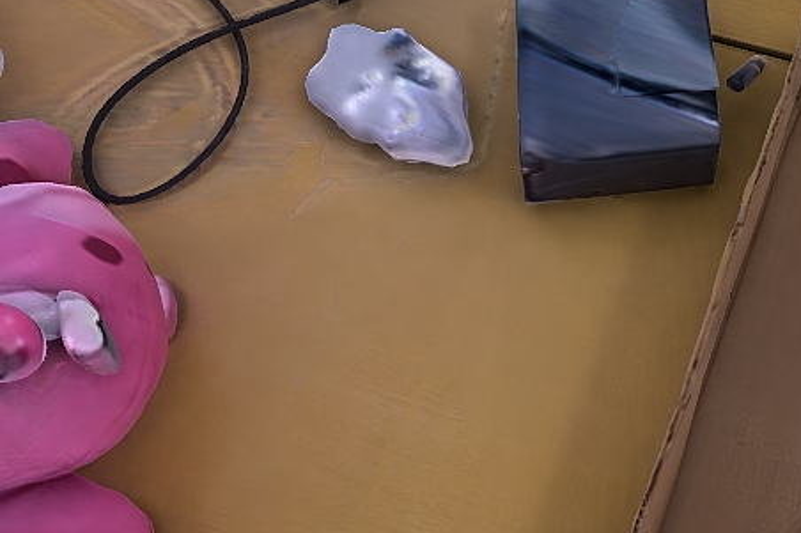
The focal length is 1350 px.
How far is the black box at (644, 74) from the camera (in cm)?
62.4
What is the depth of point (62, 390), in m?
0.54
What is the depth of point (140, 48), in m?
0.71
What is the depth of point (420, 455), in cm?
60.9
